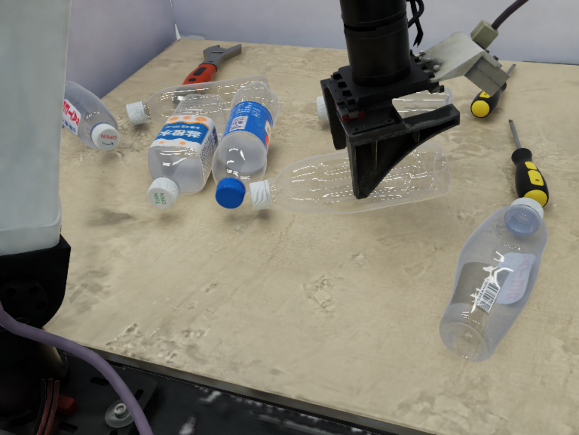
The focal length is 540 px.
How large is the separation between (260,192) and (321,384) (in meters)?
0.217

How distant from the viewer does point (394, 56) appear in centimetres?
47.6

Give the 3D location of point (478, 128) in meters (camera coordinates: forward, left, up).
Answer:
(0.718, -0.252, 0.119)

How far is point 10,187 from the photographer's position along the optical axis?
30.8 cm

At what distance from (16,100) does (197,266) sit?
0.270 meters

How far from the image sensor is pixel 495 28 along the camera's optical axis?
1.679 feet

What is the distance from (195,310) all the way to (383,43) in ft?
0.946

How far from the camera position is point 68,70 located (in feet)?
2.669

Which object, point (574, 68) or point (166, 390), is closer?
point (166, 390)

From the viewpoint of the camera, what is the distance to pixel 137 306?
492 millimetres

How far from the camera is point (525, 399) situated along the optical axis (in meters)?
0.399

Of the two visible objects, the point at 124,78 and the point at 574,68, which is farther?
the point at 124,78

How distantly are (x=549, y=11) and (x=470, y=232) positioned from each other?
515 millimetres

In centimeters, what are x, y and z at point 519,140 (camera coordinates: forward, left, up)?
(66.4, -28.4, 9.5)

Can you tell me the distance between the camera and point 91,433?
0.376 metres

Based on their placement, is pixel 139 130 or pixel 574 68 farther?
pixel 574 68

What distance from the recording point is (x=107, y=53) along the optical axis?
894mm
